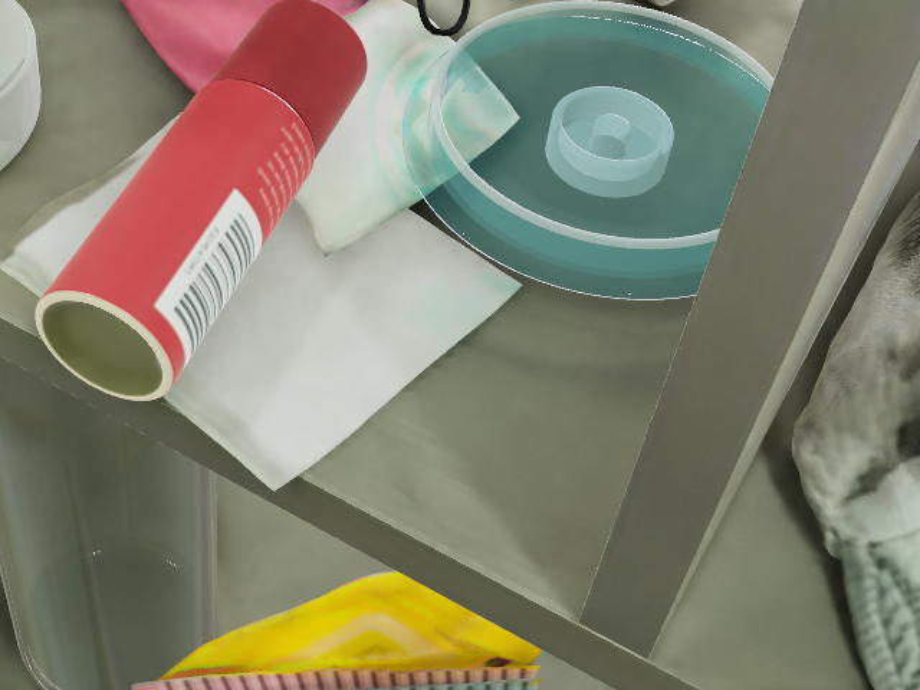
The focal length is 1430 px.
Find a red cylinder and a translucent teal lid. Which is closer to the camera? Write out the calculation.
Red cylinder: pixel (132, 332), depth ≈ 32.0 cm
Translucent teal lid: pixel (608, 167), depth ≈ 38.4 cm
Comparison: 32.0 < 38.4
Answer: red cylinder
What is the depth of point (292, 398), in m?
0.34
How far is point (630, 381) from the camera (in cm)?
35.2
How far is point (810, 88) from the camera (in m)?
0.19
